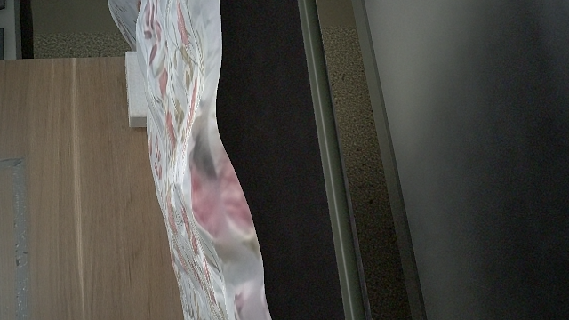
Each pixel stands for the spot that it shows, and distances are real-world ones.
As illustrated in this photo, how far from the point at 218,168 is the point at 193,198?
0.049 m

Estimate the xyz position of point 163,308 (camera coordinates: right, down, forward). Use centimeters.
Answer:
(-20.5, 25.1, 152.9)

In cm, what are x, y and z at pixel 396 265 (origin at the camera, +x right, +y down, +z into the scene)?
(31.7, 29.7, 255.3)

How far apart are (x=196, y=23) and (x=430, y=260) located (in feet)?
5.318

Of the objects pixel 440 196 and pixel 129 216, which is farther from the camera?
pixel 440 196

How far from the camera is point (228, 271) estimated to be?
74.3 cm

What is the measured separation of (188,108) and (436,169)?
1.357 m

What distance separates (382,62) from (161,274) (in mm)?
1312

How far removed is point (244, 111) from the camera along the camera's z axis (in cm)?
134.8

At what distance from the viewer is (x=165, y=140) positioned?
3.886 ft

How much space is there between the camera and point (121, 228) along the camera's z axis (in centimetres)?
157.8

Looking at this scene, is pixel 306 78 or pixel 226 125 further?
pixel 226 125

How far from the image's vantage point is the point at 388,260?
2.556m

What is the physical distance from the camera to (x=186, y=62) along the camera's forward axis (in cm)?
96.8

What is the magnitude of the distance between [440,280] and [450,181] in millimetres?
271

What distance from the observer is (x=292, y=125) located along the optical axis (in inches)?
39.70

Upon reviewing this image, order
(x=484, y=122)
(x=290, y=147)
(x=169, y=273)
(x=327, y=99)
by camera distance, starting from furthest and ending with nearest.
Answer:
(x=484, y=122), (x=169, y=273), (x=290, y=147), (x=327, y=99)

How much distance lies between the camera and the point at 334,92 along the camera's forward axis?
9.069ft

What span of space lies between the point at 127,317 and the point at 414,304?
114.0 centimetres

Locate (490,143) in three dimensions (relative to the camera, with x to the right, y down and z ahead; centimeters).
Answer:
(44.2, -3.5, 194.7)

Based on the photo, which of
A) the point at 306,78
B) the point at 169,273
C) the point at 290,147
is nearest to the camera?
the point at 306,78

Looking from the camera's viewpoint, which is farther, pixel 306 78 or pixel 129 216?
pixel 129 216

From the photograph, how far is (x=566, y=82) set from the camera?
1.611m
